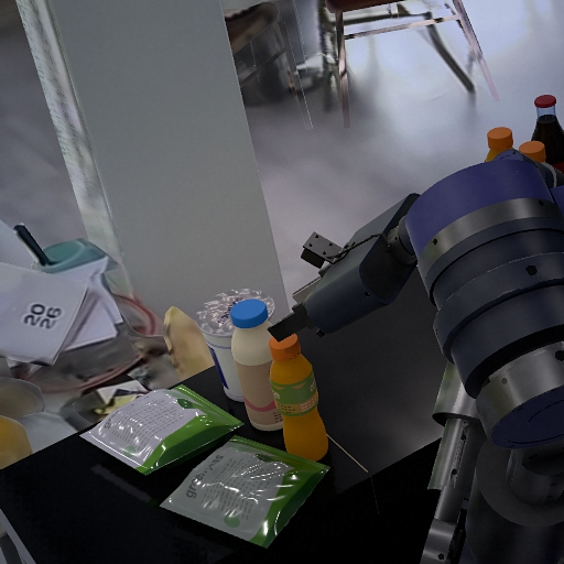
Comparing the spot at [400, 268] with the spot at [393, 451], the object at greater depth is the spot at [393, 451].
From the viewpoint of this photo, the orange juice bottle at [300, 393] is 1.54m away.
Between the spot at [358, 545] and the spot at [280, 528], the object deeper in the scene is the spot at [358, 545].
